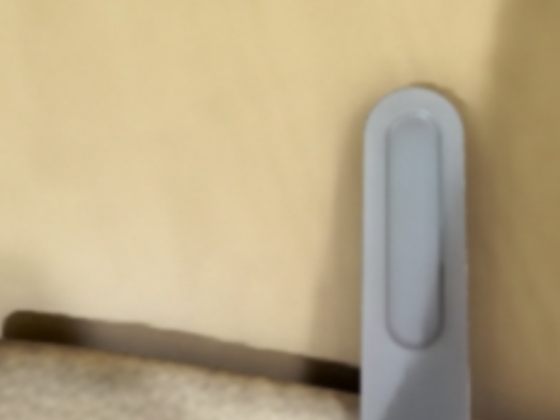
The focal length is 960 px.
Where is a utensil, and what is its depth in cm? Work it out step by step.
Pixel: (430, 180)
Edges: (361, 316), (467, 316)
Size in the image = 467 - 361 = 106 px
True size ≈ 1.9 cm
Depth = focal length × true size / size in the image = 960 × 1.9 / 106 = 17.2 cm
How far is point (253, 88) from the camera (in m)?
0.186
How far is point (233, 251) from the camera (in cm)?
18.4
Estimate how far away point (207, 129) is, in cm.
18.6
